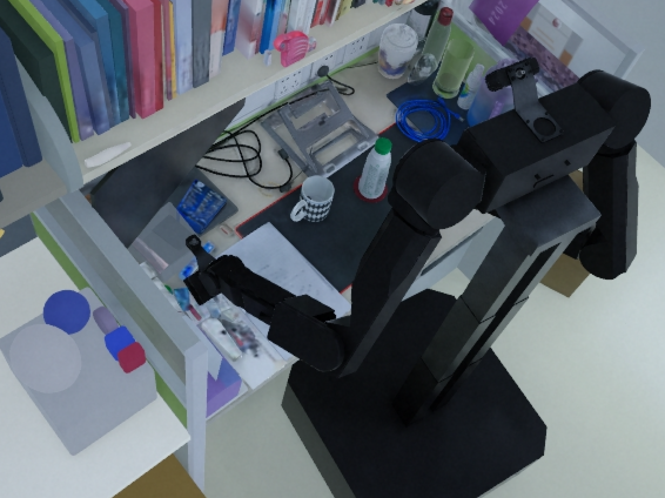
As the crow flies, the grey metal laptop stand at 307,139 to the standing book at 116,36 is 84 cm.
Going straight from the point at 323,148 to the point at 87,52 covers 93 cm.
Looking through the camera, the standing book at 116,36 is about 128 cm away.
The Euclidean distance from the point at 315,228 to the point at 455,462 measures 81 cm.
From where the picture was taken, the grey metal laptop stand at 307,139 is about 208 cm away.
